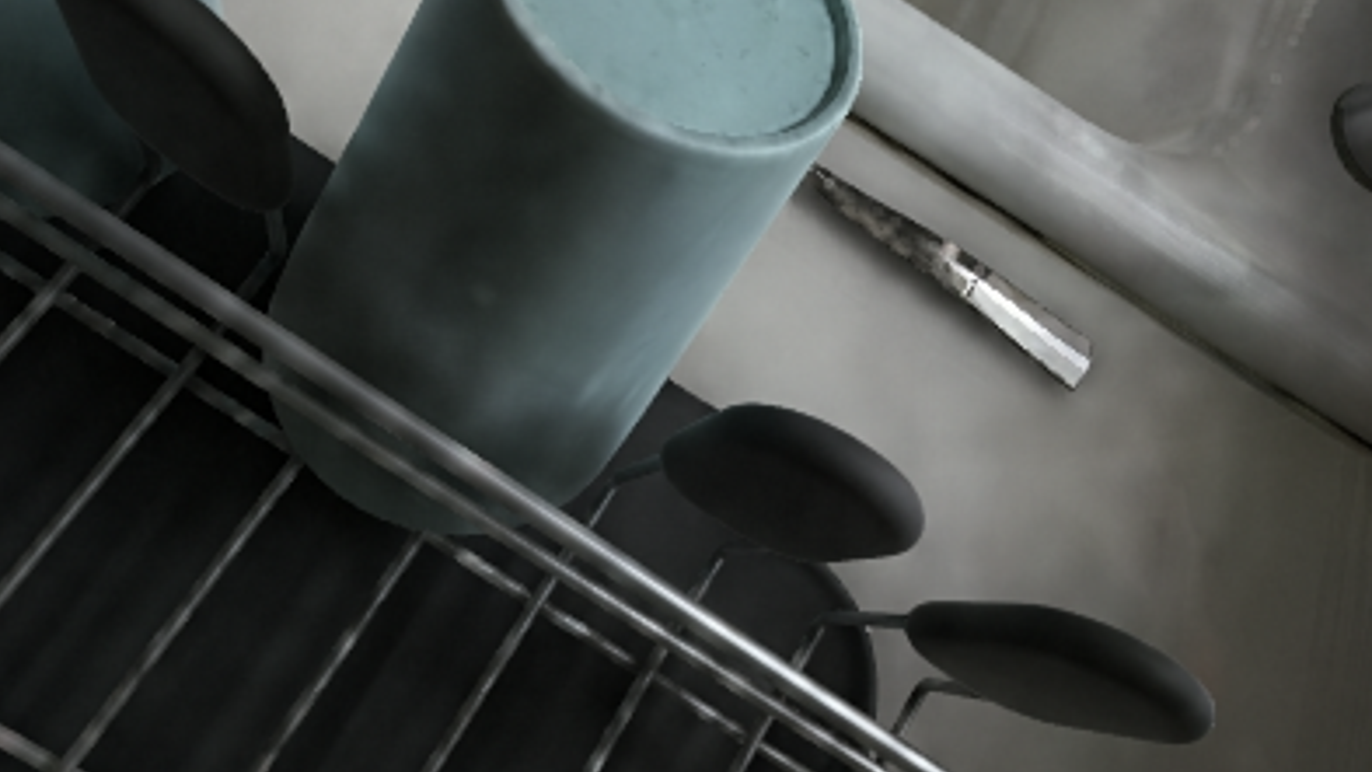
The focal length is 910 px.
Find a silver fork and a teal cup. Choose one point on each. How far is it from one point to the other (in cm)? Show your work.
Silver fork: at (993, 295), depth ≈ 29.5 cm
Teal cup: at (619, 103), depth ≈ 10.2 cm
Gap across the image ≈ 11.2 cm
Depth gap = 29.5 - 10.2 = 19.3 cm
Total distance = √(gap across the image² + depth gap²) = √(11.2² + 19.3²) = 22.3 cm
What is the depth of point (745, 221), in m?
0.123
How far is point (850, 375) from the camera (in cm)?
28.9
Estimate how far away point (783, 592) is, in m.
0.241
